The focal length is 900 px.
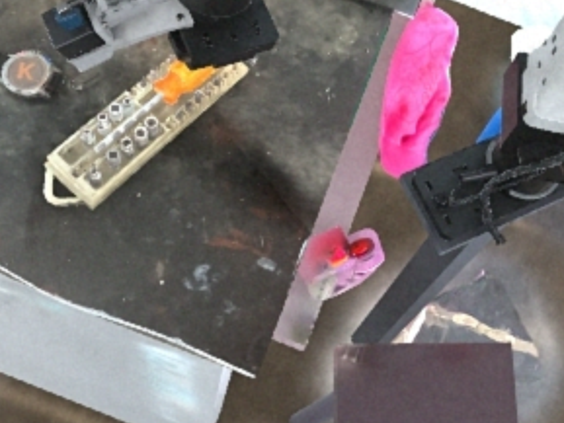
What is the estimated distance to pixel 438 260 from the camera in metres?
1.040

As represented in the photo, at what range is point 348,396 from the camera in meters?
1.043

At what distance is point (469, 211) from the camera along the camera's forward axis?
0.799 meters

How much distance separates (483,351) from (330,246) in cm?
26.6

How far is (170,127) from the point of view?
810mm

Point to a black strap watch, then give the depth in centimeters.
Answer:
(16, 75), 81.7 centimeters

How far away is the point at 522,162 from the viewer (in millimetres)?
704

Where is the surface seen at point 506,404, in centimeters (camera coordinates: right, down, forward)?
(26.0, 22.2, 105.2)

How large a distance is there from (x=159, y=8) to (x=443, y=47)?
522 mm

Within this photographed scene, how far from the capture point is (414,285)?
3.759 feet

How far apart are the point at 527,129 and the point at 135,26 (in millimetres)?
304

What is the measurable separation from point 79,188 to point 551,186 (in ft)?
1.363

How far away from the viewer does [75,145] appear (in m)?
0.795

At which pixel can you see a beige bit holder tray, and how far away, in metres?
(69, 162), 0.789 metres

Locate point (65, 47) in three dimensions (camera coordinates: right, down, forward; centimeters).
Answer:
(-14.2, -10.8, 59.1)

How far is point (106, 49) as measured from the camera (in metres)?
0.612

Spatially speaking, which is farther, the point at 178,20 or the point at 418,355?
the point at 418,355
